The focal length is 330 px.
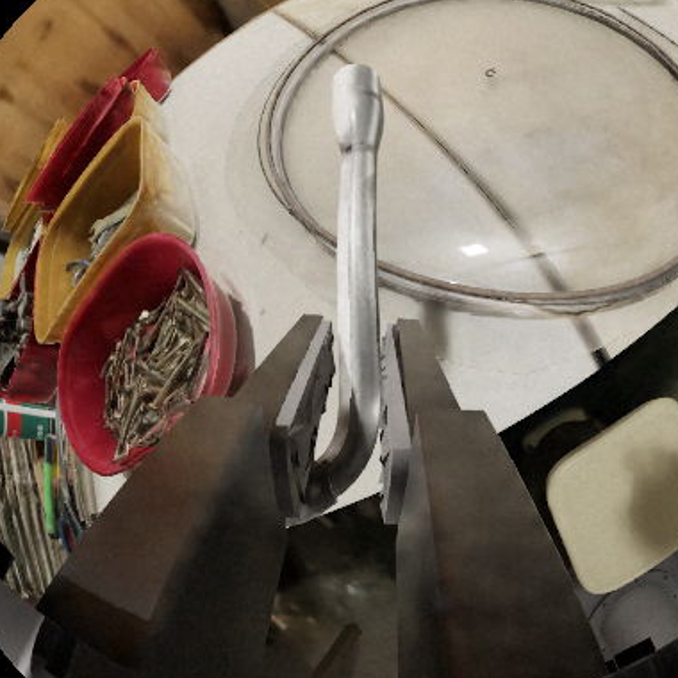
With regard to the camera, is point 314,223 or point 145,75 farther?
point 145,75

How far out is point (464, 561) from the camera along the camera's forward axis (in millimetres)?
16

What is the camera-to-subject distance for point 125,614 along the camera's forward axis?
1.2cm

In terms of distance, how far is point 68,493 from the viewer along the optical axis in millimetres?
294

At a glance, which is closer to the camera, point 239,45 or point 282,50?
point 282,50

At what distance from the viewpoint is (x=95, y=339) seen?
254 millimetres

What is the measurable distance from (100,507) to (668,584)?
3.440 feet

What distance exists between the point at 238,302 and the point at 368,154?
0.603 ft

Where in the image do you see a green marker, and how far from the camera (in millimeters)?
(50, 479), 304 millimeters

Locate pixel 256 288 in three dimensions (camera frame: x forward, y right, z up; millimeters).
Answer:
(235, -60, 36)

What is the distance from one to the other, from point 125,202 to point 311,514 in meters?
0.43

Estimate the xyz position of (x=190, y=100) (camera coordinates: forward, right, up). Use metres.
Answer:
(0.354, -0.218, 0.329)

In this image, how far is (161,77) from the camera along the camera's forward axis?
376 mm

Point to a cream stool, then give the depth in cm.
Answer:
(634,523), 33.5 cm

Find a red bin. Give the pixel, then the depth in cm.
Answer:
(102, 325), 25.1 cm

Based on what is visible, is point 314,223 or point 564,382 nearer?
point 564,382

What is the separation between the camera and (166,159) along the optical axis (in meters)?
0.27

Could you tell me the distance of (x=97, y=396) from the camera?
0.868 ft

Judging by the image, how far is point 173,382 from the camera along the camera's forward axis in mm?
205

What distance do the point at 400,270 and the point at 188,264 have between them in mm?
155
